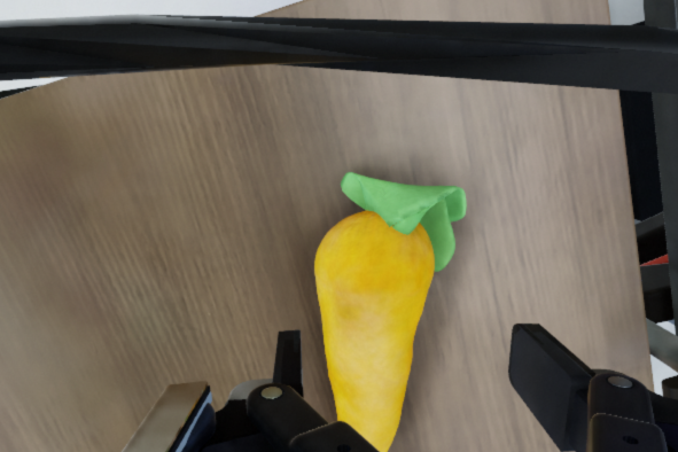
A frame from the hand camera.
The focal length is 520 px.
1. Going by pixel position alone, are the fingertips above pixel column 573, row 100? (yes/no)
no
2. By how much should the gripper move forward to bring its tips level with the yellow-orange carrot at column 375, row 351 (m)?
0.008m
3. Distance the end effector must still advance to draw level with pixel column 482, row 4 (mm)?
46mm
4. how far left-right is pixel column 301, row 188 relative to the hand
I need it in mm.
left: 33mm
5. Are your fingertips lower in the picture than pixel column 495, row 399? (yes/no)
no
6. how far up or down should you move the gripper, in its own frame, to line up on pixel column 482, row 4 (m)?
up: 0.110m
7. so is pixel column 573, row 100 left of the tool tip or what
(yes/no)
no
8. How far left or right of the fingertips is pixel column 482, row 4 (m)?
right: 0.032m
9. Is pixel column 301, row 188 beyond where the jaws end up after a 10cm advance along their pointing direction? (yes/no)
no
